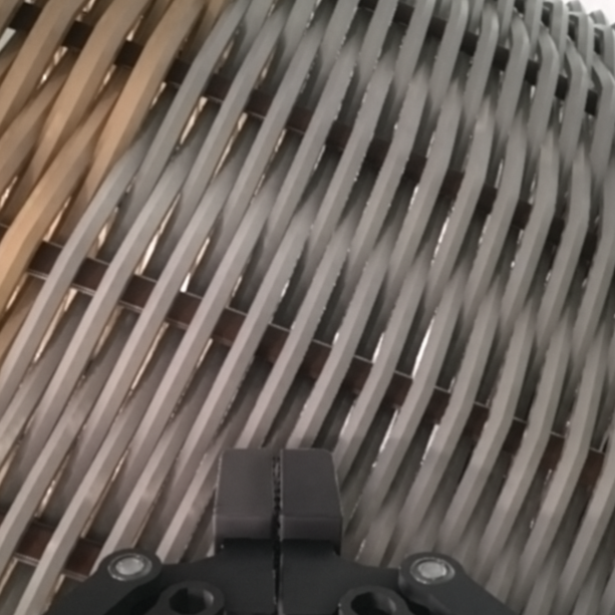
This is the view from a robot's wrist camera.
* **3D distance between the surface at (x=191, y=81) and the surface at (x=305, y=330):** 5.0 cm.
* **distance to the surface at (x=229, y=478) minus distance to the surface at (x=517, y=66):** -6.5 cm.
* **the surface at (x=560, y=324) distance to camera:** 17.6 cm.
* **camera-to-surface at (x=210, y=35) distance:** 19.0 cm.
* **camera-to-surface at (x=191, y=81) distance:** 18.1 cm.
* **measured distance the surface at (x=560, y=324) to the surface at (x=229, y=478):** 6.7 cm.
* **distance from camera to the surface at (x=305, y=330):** 16.3 cm.
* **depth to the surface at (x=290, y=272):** 16.8 cm.
